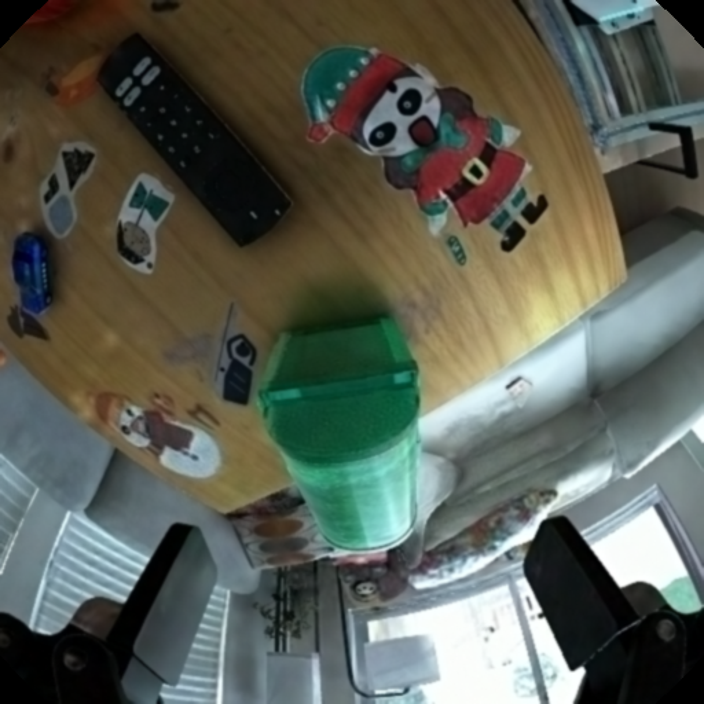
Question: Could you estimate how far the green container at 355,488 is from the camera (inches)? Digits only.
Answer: 5.8

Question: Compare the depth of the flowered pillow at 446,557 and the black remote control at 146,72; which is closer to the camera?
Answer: black remote control

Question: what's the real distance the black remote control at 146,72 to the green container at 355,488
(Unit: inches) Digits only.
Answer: 9.7

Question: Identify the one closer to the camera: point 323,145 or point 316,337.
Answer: point 323,145

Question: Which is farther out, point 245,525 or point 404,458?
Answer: point 245,525

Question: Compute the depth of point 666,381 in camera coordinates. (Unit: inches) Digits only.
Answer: 35.3

